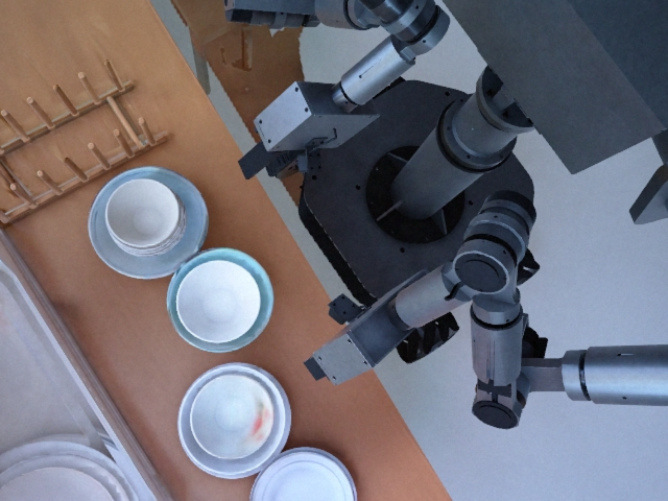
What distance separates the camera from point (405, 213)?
136.3 centimetres

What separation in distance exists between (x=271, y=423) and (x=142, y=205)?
362mm

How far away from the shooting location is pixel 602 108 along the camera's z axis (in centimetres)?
53.8

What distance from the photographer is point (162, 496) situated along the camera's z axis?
79.8 cm

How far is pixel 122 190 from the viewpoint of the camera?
0.788 m

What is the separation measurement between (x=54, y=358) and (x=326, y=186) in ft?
2.508

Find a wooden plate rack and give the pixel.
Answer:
(106, 167)

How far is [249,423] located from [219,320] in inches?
6.13

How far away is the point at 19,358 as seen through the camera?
800mm

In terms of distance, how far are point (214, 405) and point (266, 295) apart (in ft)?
0.572

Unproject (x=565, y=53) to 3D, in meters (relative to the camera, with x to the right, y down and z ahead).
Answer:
(0.218, -0.186, 0.537)

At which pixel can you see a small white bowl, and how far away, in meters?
(223, 424), 0.823 meters

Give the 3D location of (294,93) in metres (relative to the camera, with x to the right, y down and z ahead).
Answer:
(-0.044, -0.178, 0.643)

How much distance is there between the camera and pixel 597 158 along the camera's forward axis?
24.24 inches

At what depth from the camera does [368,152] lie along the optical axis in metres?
1.410

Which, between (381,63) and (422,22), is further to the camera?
(381,63)

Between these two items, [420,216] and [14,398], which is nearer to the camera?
[14,398]

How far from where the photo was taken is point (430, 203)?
1.244 m

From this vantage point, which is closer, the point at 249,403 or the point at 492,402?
the point at 492,402
